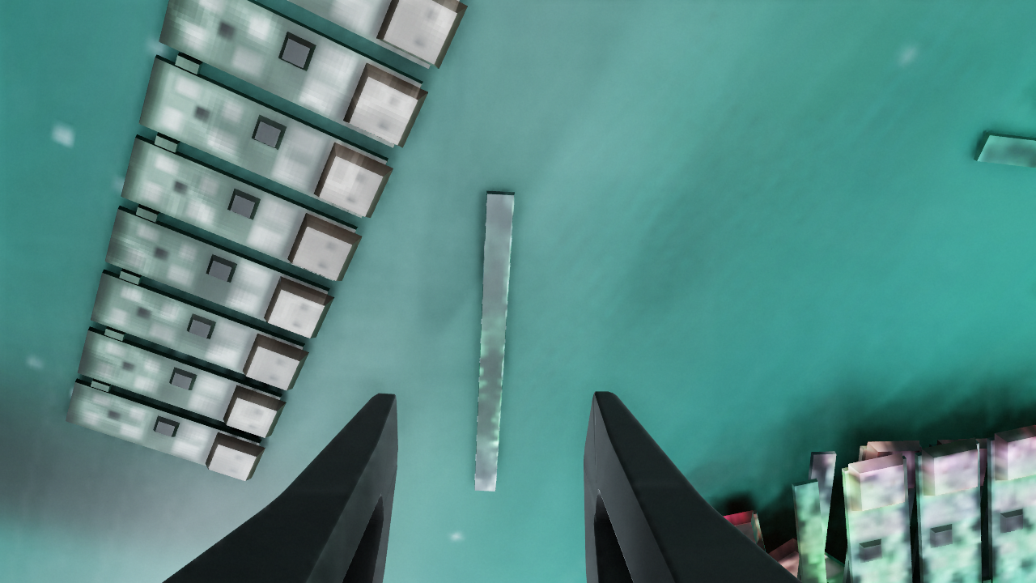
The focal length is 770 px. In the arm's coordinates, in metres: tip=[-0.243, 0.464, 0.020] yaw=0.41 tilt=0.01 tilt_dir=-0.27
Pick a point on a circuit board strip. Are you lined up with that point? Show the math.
Circuit board strip: pixel (160, 435)
Going straight down, the gripper lands at: (494, 371)
Gap right in the picture ≈ -0.058 m
Gap up in the picture ≈ -0.018 m
Picture right, in the arm's axes = (cos(yaw), sin(yaw)) = (cos(0.41), sin(0.41)) = (0.917, 0.399)
Picture up, in the arm's axes = (-sin(yaw), cos(yaw)) = (-0.399, 0.917)
Move = gap right × picture right + gap up × picture up = -0.058 × (0.917, 0.399) + (-0.018) × (-0.399, 0.917) = (-0.046, -0.040) m
Target = tip + move = (-0.243, 0.464) + (-0.046, -0.040) = (-0.289, 0.424) m
Distance to move = √((-0.046)² + (-0.040)²) = 0.061 m
Lined up (within 0.02 m)? 0.061 ≥ 0.02, so no
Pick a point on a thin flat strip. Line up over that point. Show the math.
Thin flat strip: pixel (493, 300)
Going straight down, the gripper lands at: (494, 371)
Gap right in the picture ≈ -0.001 m
Gap up in the picture ≈ 0.015 m
Picture right, in the arm's axes = (cos(yaw), sin(yaw)) = (cos(0.41), sin(0.41)) = (0.917, 0.399)
Picture up, in the arm's axes = (-sin(yaw), cos(yaw)) = (-0.399, 0.917)
Move = gap right × picture right + gap up × picture up = -0.001 × (0.917, 0.399) + 0.015 × (-0.399, 0.917) = (-0.007, 0.013) m
Target = tip + move = (-0.243, 0.464) + (-0.007, 0.013) = (-0.250, 0.477) m
Distance to move = √((-0.007)² + 0.013²) = 0.015 m
Lined up before moving (within 0.02 m)? 0.015 < 0.02, so yes
